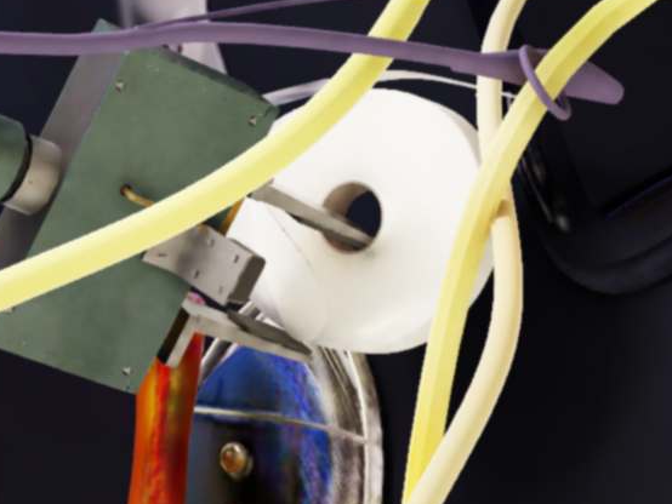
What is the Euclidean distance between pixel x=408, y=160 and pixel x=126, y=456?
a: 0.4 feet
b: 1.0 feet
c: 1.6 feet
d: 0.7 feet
b

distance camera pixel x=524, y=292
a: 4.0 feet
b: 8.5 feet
a

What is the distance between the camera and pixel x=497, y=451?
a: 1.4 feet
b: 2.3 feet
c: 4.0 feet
c

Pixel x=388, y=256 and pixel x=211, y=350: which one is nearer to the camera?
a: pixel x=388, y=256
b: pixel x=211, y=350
a

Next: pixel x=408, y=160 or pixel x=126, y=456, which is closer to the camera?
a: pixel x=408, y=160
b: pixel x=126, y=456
a

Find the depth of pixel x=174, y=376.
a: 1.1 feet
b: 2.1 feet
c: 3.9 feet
c

